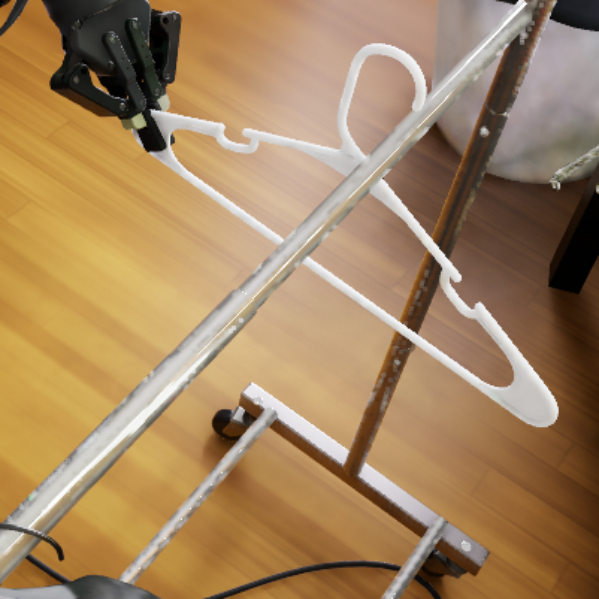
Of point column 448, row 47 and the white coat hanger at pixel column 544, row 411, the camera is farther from point column 448, row 47.
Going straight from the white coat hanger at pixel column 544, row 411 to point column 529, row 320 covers 0.98 m.
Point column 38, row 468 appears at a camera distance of 1.58 m.
